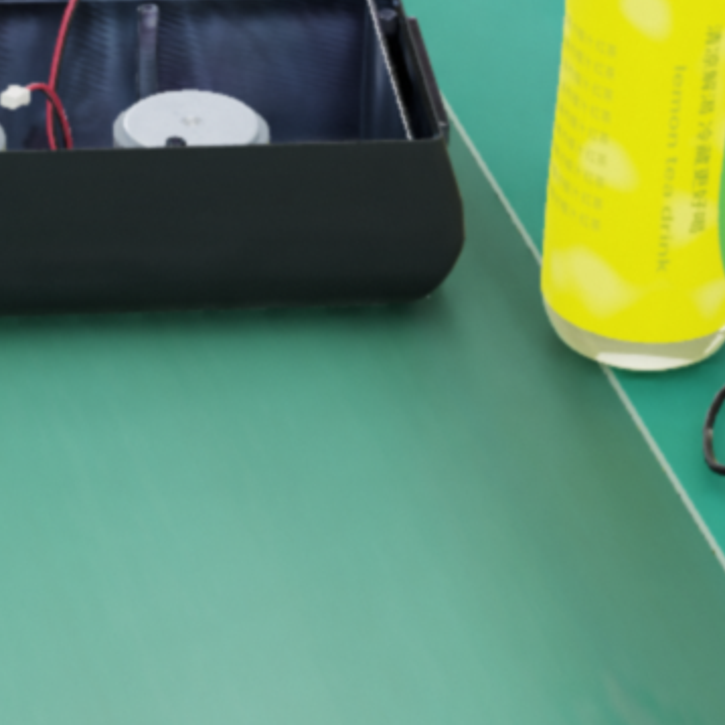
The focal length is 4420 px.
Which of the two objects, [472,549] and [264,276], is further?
[264,276]

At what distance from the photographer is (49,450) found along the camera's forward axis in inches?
49.15

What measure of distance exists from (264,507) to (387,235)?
106 mm

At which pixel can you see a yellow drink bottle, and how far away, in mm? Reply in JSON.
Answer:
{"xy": [671, 45], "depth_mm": 1228}

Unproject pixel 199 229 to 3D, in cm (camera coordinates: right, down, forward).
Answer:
(-4.7, -3.8, 128.3)

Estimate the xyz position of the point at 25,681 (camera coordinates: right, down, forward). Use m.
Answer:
(-0.088, 0.083, 1.155)

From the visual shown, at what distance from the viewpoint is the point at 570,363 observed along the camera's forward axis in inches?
51.18

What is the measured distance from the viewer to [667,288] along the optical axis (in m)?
1.269

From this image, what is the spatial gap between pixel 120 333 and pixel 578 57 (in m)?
0.163

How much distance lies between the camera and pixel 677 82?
1.234m

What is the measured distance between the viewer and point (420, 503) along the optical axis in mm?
1234

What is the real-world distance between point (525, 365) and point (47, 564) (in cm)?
17.4

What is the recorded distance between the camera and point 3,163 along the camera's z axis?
126.3 centimetres

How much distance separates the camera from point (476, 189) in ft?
4.546

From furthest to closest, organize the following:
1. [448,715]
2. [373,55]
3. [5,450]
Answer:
[373,55] > [5,450] > [448,715]

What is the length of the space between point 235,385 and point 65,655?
0.142 meters

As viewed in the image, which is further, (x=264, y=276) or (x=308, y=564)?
(x=264, y=276)

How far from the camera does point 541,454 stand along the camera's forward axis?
1.258m
